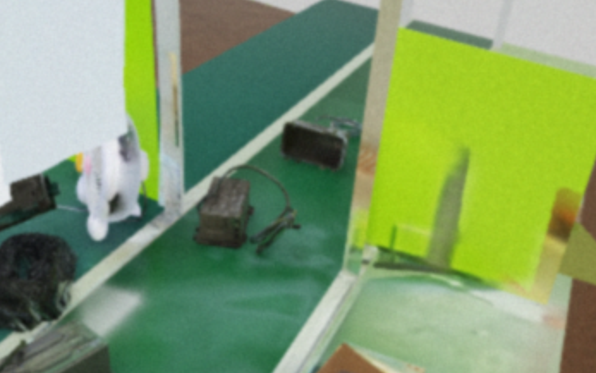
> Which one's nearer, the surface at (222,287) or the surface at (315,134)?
That would be the surface at (222,287).
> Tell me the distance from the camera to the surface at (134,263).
It's roughly 146cm from the lens.
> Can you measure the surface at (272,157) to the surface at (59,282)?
Somewhere around 73cm.
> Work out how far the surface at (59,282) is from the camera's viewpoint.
Looks like 134cm.
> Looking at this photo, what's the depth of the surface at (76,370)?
It's 112cm away.
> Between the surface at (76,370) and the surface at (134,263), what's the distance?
Estimated: 37cm.
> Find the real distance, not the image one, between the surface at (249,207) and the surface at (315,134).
Straight line: 37cm.
